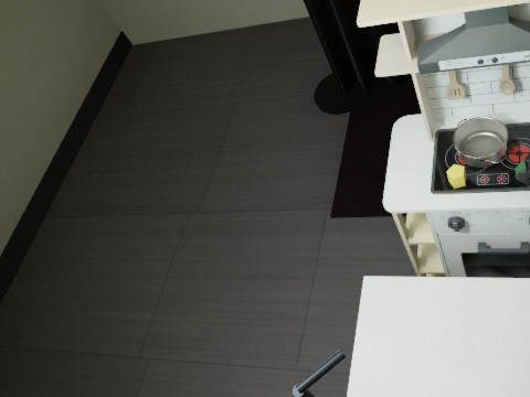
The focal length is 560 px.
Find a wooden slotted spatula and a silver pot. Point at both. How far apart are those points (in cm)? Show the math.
Wooden slotted spatula: at (452, 85), depth ≈ 126.5 cm
Silver pot: at (480, 147), depth ≈ 130.3 cm
Offset in the image plane ≈ 15.7 cm
Depth offset = 130.3 − 126.5 = 3.8 cm
Total distance = √(offset in the image plane² + depth offset²) = √(15.7² + 3.8²) = 16.2 cm
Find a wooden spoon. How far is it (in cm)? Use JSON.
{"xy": [505, 88], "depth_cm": 125.0}
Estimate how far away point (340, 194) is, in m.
2.063
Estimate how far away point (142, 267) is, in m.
2.172
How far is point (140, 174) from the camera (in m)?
2.487
